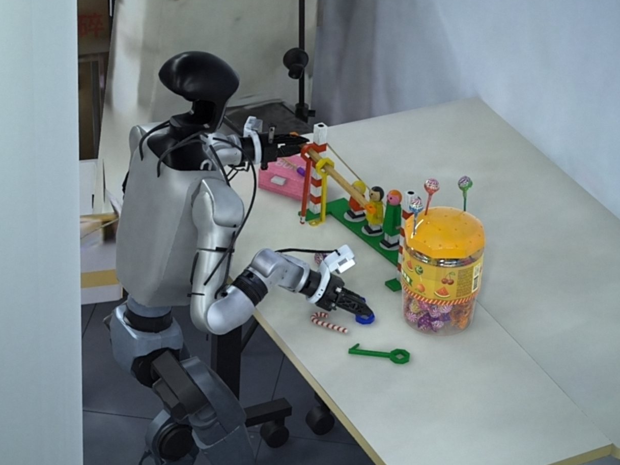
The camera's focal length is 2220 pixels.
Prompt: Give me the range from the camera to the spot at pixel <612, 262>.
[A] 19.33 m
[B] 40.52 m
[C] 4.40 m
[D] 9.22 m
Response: C

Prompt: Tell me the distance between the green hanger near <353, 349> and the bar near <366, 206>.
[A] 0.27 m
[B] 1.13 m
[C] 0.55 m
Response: A

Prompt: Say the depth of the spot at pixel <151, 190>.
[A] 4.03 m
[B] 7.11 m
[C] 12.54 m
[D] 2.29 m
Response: A

